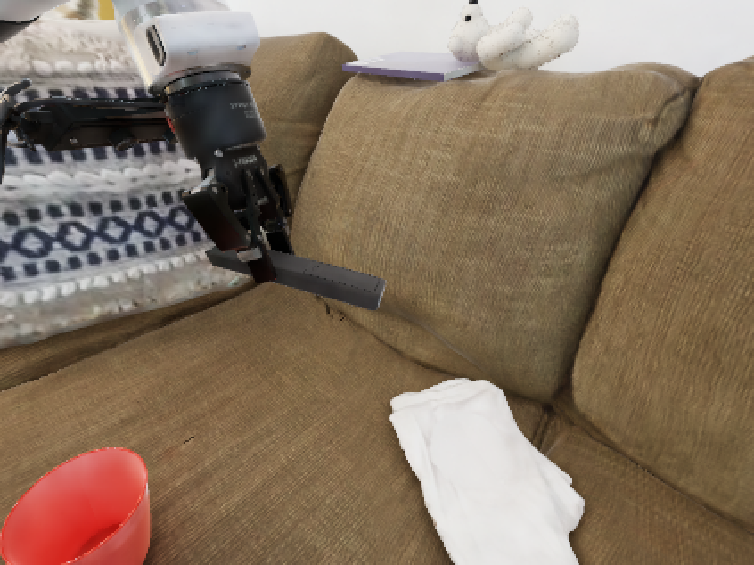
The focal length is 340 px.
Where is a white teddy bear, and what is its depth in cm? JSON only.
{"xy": [532, 45], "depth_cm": 47.9}
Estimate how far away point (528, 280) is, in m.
0.424
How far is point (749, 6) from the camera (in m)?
0.490
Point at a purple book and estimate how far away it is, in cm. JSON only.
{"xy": [448, 65], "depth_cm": 53.9}
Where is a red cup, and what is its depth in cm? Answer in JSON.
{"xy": [106, 499], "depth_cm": 28.3}
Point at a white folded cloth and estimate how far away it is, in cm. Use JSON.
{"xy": [458, 433], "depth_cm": 37.8}
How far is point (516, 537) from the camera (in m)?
0.298
